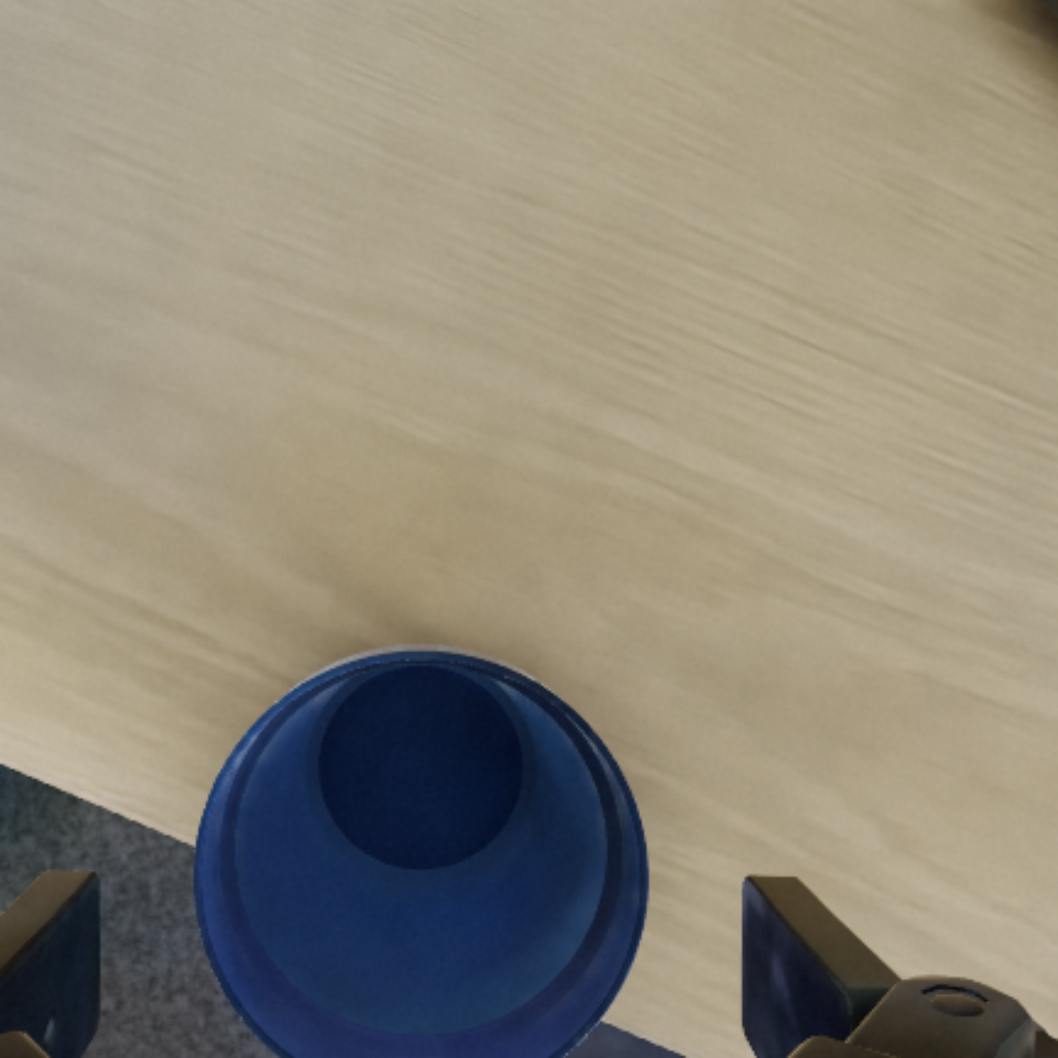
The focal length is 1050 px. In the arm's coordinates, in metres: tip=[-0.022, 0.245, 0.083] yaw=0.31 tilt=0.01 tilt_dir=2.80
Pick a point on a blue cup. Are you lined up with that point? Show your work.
Blue cup: at (375, 868)
Where the gripper would land: (420, 765)
Offset right in the picture ≈ -0.011 m
Offset up in the picture ≈ -0.025 m
Picture right, in the arm's axes = (cos(yaw), sin(yaw)) = (cos(0.31), sin(0.31)) = (0.952, 0.305)
Picture up, in the arm's axes = (-sin(yaw), cos(yaw)) = (-0.305, 0.952)
Move = offset right · picture right + offset up · picture up = -0.011 · (0.952, 0.305) + (-0.025) · (-0.305, 0.952) = (-0.003, -0.027) m
New position = tip + move = (-0.022, 0.245) + (-0.003, -0.027) = (-0.025, 0.218) m
Distance to move = √((-0.003)² + (-0.027)²) = 0.027 m
Lined up (within 0.02 m)? 0.027 ≥ 0.02, so no
